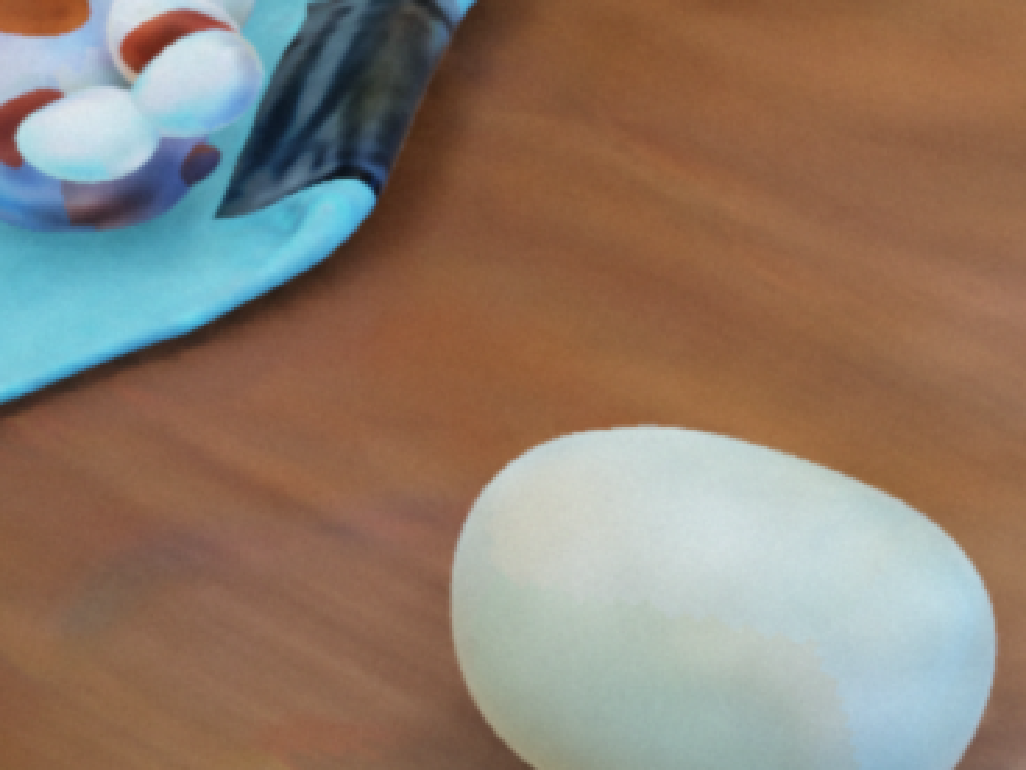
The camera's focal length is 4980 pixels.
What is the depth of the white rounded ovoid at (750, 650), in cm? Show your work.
Physical size ≈ 5.4 cm
Opposite edges: (457, 552), (977, 726)
Size in the image = sqrt((977 - 457)^2 + (726 - 552)^2) = 548 px
Depth = focal length * physical size / size in the image = 4980 * 5.4 / 548 = 49.1 cm
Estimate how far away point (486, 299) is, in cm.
58.0
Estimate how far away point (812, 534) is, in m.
0.48
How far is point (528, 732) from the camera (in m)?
0.48
